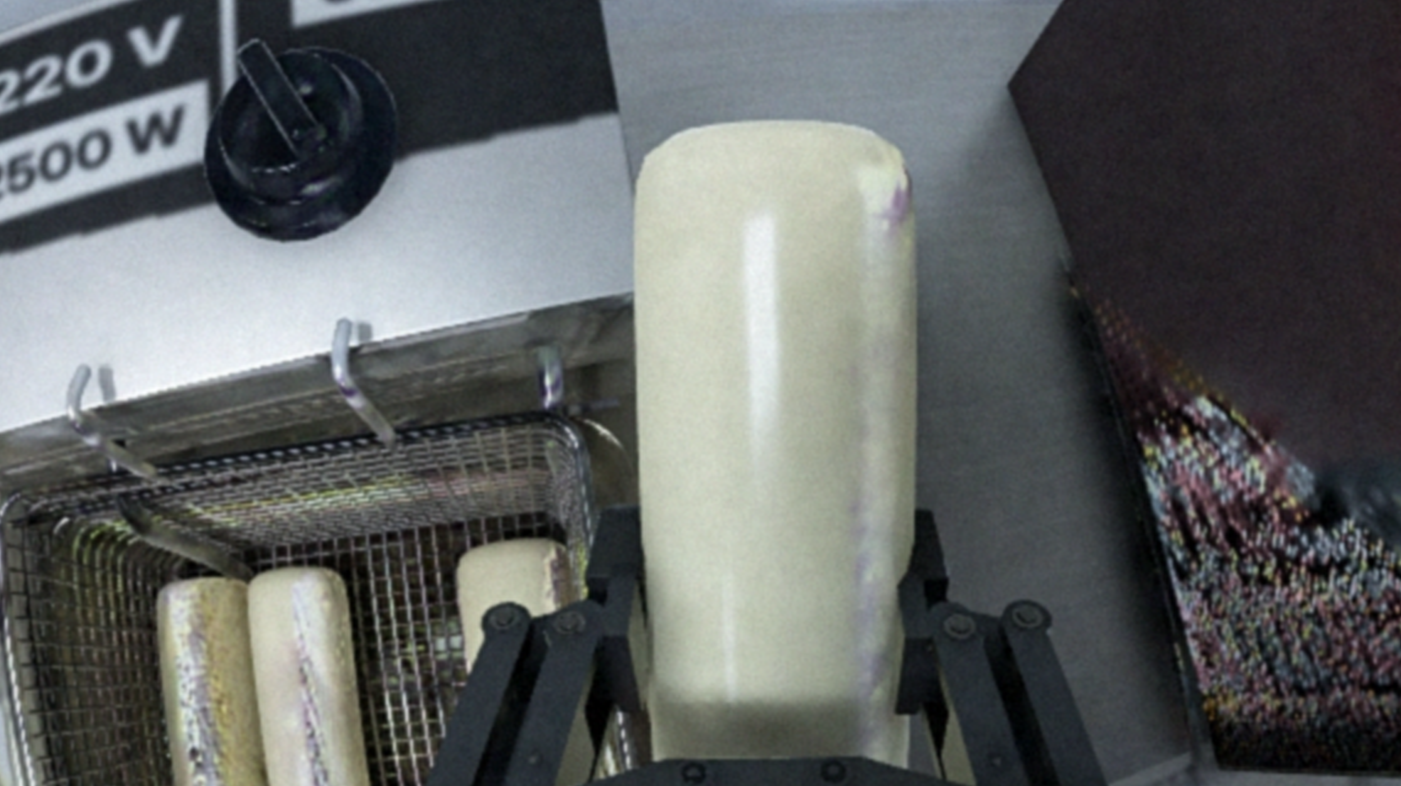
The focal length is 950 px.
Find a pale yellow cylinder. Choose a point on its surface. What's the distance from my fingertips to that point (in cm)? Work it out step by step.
Where the fingertips would meet: at (767, 534), depth ≈ 16.1 cm
Pale yellow cylinder: at (804, 416), depth ≈ 12.7 cm
Ahead = object depth - fingertip depth = 12.7 - 16.1 = -3.4 cm
Right of the fingertips ≈ 0.5 cm
Down from the fingertips ≈ -1.9 cm
Total distance = √(ahead² + right² + down²) = √((-3.4)² + 0.5² + (-1.9)²) = 3.9 cm
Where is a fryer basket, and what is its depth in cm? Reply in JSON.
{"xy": [160, 472], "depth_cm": 24.0}
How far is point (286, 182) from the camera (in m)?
0.212
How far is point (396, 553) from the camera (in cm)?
37.3
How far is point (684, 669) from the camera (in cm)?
13.7
